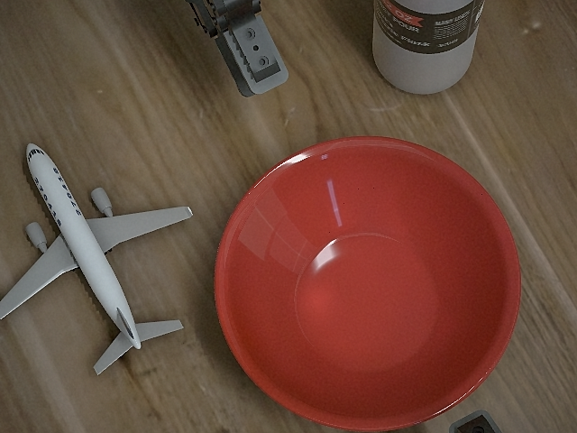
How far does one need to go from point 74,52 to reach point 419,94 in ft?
0.70

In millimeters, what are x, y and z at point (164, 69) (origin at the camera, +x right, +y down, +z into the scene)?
(-76, -90, 889)

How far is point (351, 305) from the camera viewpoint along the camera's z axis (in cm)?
83.2

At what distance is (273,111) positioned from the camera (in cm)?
87.8

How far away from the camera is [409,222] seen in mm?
834

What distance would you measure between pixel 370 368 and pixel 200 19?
0.22 m

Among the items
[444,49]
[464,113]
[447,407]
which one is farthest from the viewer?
[464,113]

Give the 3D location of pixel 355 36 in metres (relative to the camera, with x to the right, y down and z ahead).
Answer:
(0.041, -0.110, 0.891)

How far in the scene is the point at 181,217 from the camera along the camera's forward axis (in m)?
0.84

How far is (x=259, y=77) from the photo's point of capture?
76.1cm

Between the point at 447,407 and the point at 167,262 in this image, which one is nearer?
the point at 447,407

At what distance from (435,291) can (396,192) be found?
0.06 m

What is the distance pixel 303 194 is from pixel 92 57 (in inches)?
6.72

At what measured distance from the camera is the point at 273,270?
824mm

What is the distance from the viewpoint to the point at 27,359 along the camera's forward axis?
835 mm

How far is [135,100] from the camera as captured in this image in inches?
34.77

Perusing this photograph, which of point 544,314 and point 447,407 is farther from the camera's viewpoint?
point 544,314

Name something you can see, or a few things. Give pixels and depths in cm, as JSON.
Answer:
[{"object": "white toy airplane", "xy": [87, 251], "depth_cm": 82.9}, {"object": "red bowl", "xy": [384, 330], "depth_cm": 82.7}]
